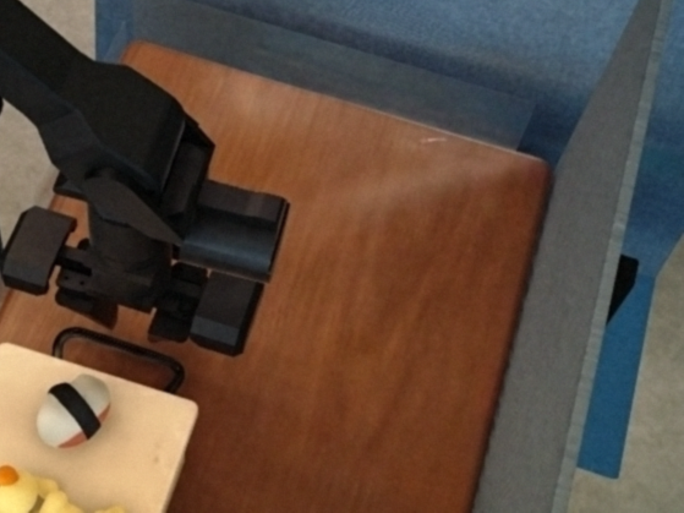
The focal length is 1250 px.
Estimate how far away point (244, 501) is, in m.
0.940
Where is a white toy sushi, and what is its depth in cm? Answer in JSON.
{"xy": [83, 400], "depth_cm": 82.3}
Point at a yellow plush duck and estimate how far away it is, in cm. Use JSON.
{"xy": [7, 500], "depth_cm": 79.5}
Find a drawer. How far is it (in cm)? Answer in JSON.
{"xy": [107, 340], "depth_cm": 95.8}
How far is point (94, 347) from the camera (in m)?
0.999
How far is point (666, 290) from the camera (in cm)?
181.1
